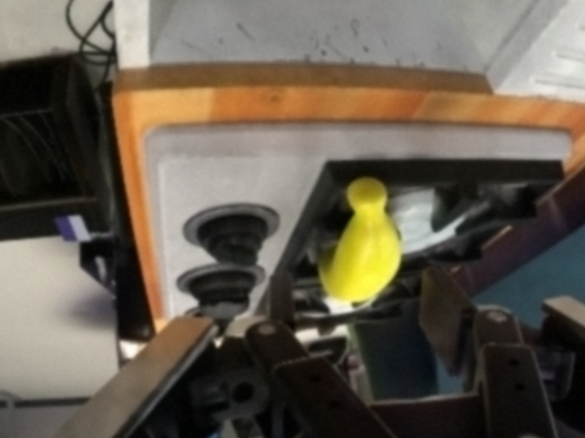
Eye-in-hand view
Input: need width of the stove knob at pixel (213, 287)
Output: 3.6cm
Input: Tell me the distance from the camera to the stove knob at pixel (213, 287).
Output: 30.8cm
